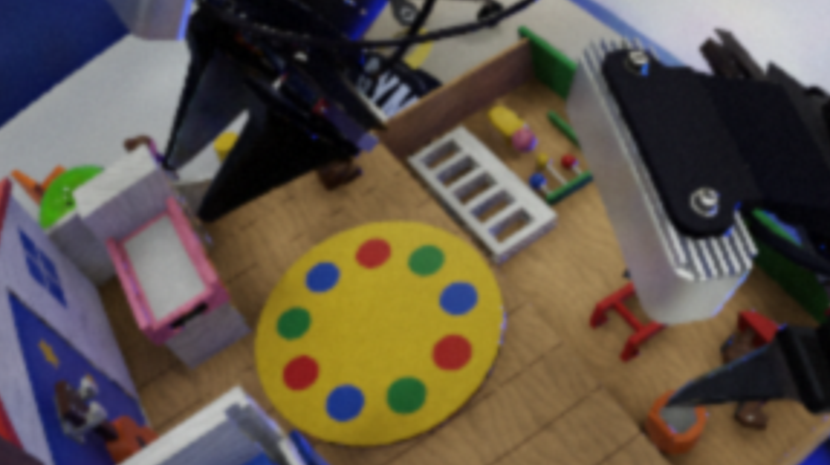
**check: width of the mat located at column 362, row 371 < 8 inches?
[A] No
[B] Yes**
B

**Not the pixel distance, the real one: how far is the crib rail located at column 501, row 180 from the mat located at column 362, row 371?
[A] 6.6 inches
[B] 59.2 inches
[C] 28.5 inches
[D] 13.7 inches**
A

